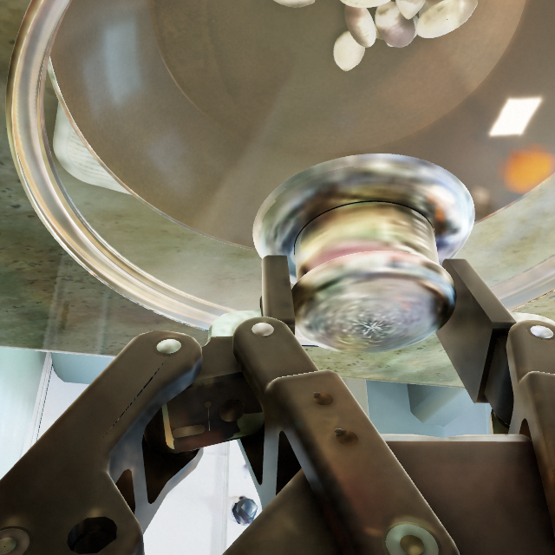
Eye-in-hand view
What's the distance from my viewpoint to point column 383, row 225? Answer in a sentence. The z-distance from the camera to point column 383, row 225 is 14.8 cm.
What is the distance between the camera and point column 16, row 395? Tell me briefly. Point column 16, row 395 sits 136.1 cm from the camera.
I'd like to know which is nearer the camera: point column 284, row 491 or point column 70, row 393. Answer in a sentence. Of point column 284, row 491 and point column 70, row 393, nearest the camera position is point column 284, row 491.
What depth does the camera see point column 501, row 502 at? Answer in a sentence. From the look of it, point column 501, row 502 is 8.5 cm from the camera.
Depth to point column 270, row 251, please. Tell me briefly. Point column 270, row 251 is at a depth of 16.9 cm.
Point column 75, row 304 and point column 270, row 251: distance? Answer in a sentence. Taking depth into account, point column 75, row 304 and point column 270, row 251 are 28.8 cm apart.
